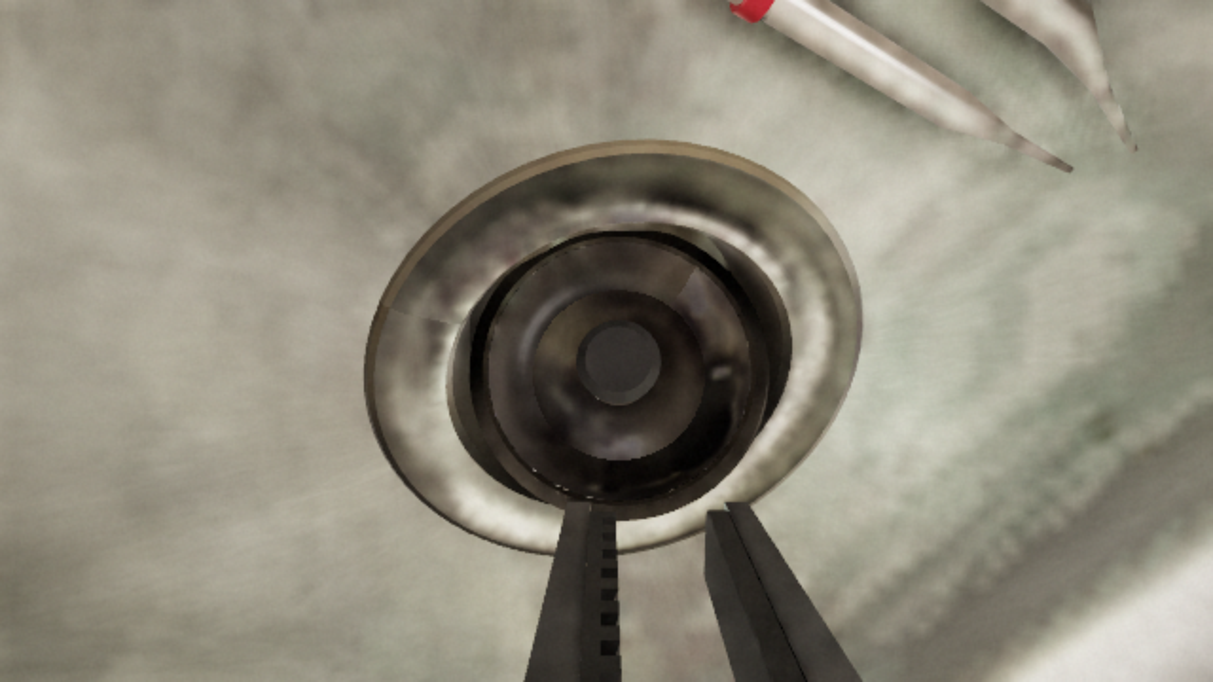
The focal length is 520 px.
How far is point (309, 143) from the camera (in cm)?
7.1
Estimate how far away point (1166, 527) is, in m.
0.15
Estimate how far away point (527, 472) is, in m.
0.11
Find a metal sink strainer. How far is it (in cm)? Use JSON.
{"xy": [592, 340], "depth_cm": 10.9}
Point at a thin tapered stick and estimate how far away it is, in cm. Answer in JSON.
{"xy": [851, 53], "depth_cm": 6.5}
